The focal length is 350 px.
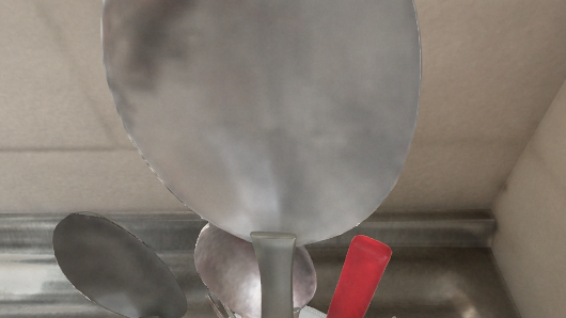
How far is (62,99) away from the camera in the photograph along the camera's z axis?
0.242 m

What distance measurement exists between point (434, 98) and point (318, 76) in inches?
7.98

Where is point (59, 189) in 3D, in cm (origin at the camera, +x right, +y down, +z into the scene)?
(-18.9, 2.5, 31.2)

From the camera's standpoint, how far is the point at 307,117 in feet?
0.179

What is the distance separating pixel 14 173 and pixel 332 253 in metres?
0.273

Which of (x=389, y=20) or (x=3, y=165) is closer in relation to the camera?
(x=389, y=20)

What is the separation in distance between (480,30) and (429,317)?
0.724 feet

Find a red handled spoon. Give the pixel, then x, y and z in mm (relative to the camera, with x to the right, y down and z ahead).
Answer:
[108,256], at (-59, 33, 124)

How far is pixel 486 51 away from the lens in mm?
198

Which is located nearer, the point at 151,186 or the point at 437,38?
the point at 437,38

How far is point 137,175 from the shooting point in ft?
0.965

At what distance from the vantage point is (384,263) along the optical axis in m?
0.131

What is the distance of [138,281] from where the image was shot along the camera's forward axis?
0.441ft

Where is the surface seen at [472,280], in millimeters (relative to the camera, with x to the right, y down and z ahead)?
(161, 102, 286)

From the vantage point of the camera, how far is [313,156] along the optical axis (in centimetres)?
6.0

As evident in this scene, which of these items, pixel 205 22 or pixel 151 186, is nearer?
pixel 205 22

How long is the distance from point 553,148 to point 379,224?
14.4cm

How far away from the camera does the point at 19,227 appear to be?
1.094 feet
